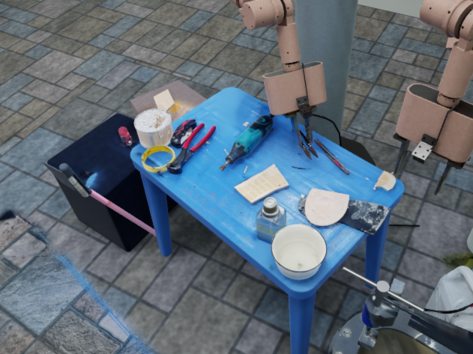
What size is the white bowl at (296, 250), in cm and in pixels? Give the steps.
Real size: about 12.0 cm
Edges: (275, 263), (324, 238)
Apparent size = sqrt((324 - 275)^2 + (263 - 238)^2) = 55 px
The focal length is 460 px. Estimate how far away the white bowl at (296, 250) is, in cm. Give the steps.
Depth = focal length * real size / apparent size = 460 * 12.0 / 55 = 100.4 cm
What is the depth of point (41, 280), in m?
1.558
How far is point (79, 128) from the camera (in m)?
2.075
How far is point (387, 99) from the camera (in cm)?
217.4
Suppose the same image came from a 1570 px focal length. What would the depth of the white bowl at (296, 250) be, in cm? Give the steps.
Depth = focal length * real size / apparent size = 1570 * 12.0 / 55 = 342.5 cm
